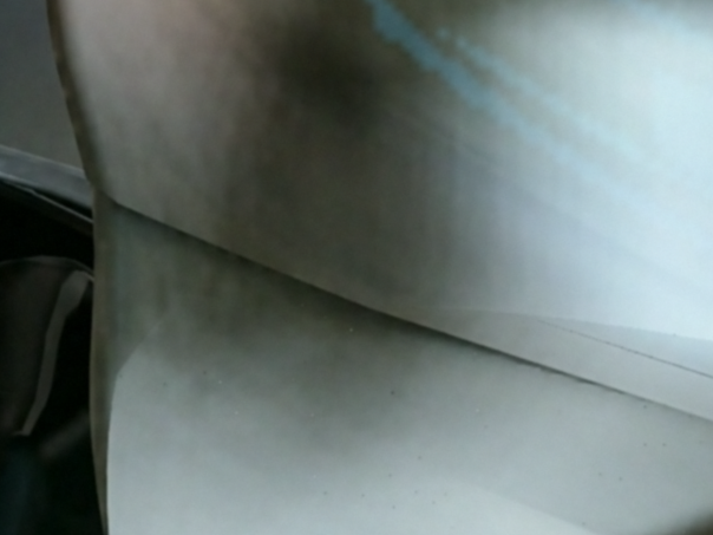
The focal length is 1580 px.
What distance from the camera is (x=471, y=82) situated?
5.3 cm

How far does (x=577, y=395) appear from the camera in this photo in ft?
0.178

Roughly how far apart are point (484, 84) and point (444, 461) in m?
0.013

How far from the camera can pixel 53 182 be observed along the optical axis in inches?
14.54

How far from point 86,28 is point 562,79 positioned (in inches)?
0.63

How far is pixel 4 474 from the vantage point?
0.074 metres

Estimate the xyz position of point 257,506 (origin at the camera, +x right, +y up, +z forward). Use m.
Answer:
(-0.003, -0.008, 0.056)

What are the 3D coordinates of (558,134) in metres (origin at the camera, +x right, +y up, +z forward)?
(0.007, 0.004, 0.053)

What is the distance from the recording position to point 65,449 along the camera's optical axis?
3.25 inches

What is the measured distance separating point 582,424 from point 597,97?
0.037 feet

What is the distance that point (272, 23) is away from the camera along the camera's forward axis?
0.052 meters

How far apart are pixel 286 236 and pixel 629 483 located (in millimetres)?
15

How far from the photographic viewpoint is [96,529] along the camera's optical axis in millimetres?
86

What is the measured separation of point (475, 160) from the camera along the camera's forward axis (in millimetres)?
52

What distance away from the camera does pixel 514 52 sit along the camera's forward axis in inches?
2.09

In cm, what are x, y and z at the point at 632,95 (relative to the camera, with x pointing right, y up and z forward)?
(0.9, 0.6, 5.4)
